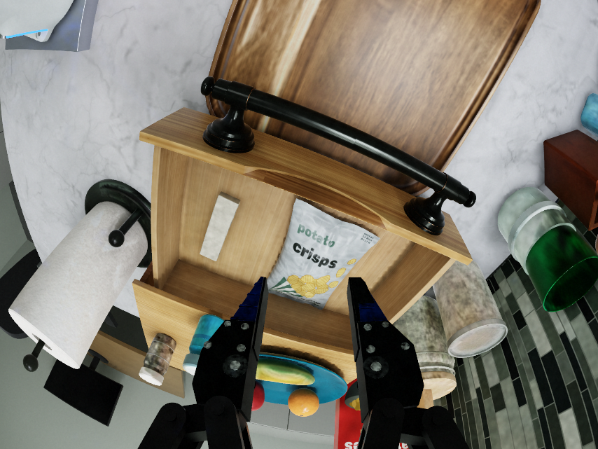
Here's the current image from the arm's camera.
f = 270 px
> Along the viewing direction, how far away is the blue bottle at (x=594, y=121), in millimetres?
About 204 millimetres
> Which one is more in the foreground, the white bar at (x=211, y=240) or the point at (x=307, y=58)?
The point at (x=307, y=58)
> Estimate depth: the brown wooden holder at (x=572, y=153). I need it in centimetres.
About 22.4 centimetres
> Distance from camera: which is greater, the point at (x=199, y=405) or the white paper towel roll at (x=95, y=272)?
The white paper towel roll at (x=95, y=272)
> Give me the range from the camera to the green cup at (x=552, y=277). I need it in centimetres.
About 22.1 centimetres
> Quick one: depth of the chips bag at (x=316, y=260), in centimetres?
About 36.7 centimetres
